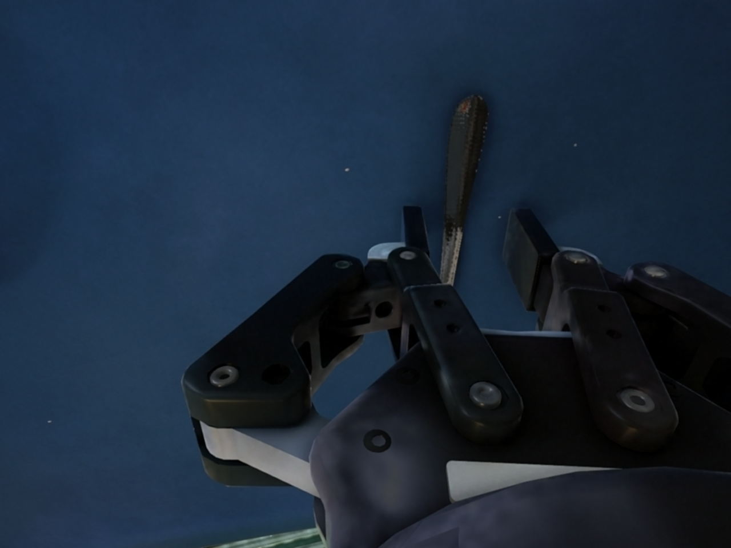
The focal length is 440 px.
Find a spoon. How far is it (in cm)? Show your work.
Pixel: (473, 125)
Edges: (440, 265), (475, 94)
Size in pixels = sqrt((475 - 440)^2 + (265 - 94)^2) = 175 px
Real size: about 6.5 cm
Depth = focal length * real size / size in pixels = 440 * 6.5 / 175 = 16.3 cm
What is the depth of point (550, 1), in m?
0.139
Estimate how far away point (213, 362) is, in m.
0.086
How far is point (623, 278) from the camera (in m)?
0.123
